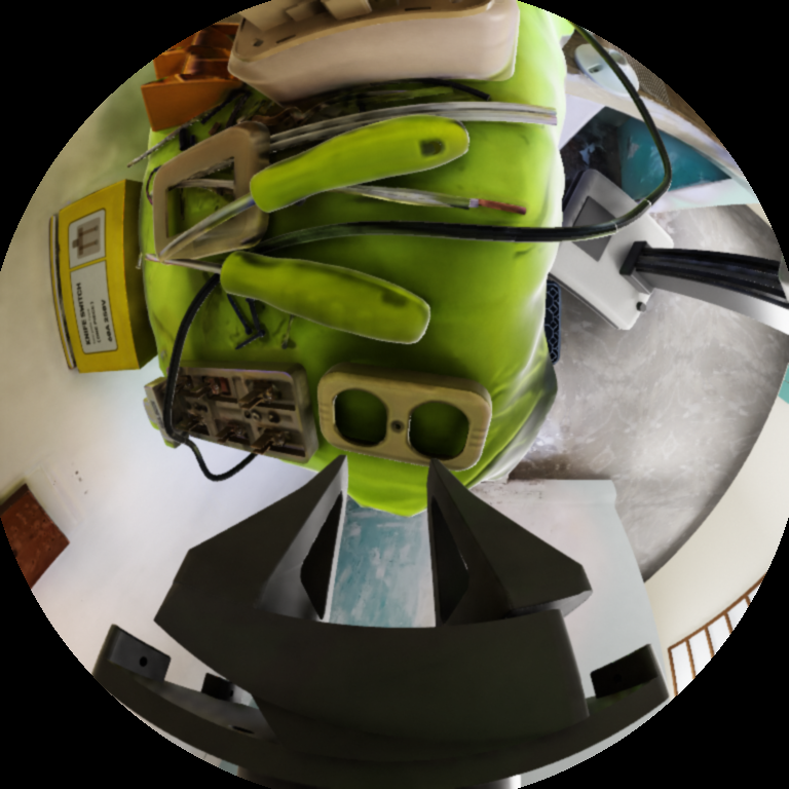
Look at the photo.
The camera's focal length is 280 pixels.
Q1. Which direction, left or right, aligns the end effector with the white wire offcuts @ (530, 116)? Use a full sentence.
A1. To center on the white wire offcuts @ (530, 116), the arm must translate right.

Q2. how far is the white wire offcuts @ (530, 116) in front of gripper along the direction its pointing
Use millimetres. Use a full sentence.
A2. Depth-wise, along the approach, the white wire offcuts @ (530, 116) lies in front of the fingers by 24 millimetres.

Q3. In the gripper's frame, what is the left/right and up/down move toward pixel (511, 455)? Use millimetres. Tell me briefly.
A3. Shift 83 millimetres right and 42 millimetres down.

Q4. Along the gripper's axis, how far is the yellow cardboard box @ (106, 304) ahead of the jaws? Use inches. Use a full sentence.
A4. Ignoring sideways offset, the yellow cardboard box @ (106, 304) is ahead of the fingertips along the gripper's pointing direction by 3 inches.

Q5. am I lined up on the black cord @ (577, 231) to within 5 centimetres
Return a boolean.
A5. false

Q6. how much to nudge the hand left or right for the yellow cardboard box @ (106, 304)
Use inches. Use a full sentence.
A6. The lateral shift required before the jaws line up with the yellow cardboard box @ (106, 304) is 9 inches left.

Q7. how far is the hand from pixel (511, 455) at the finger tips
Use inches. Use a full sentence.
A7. The straight-line distance between the gripper tips and pixel (511, 455) is 4 inches.

